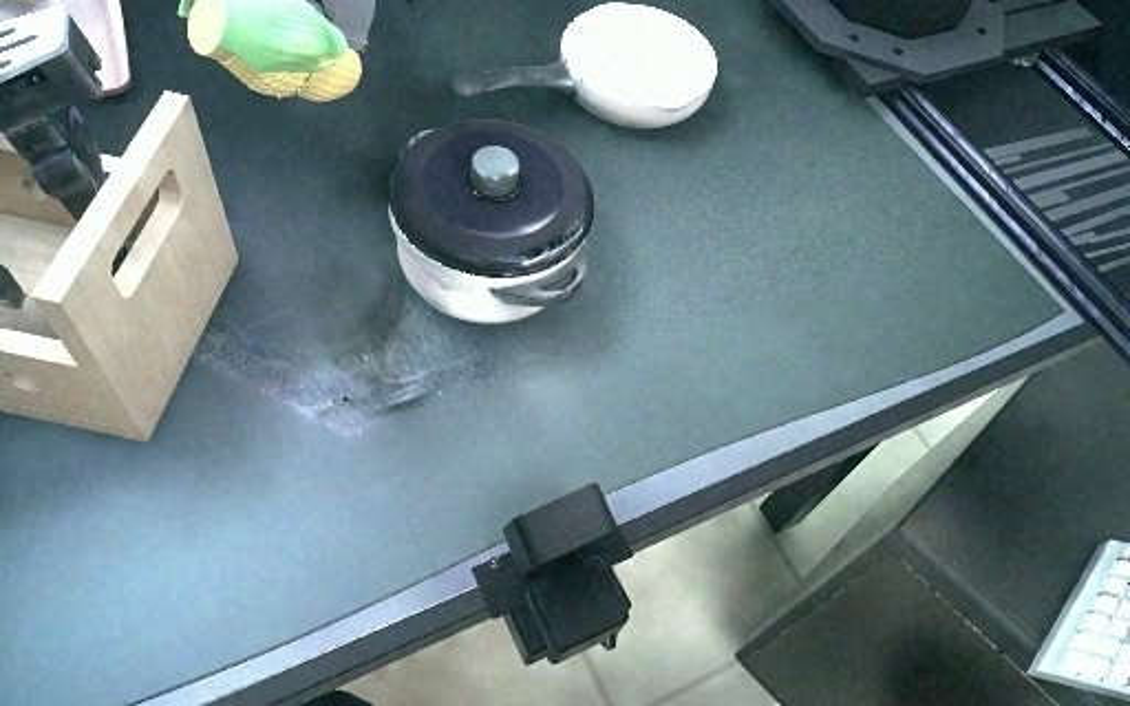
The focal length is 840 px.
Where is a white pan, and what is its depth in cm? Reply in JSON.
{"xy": [616, 45], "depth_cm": 67.0}
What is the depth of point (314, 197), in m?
0.548
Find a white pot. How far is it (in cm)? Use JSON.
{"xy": [488, 296], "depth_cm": 47.7}
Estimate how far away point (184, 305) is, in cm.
45.0
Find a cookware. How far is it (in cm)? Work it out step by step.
Position in the image: (480, 208)
Opposite edges: (388, 198), (593, 198)
Size in pixels = 593 - 388 = 205 px
True size ≈ 11.7 cm
Depth = focal length × true size / size in pixels = 840 × 11.7 / 205 = 47.9 cm
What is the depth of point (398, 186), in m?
0.470
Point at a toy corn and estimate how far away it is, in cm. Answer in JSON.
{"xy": [294, 49], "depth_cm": 33.4}
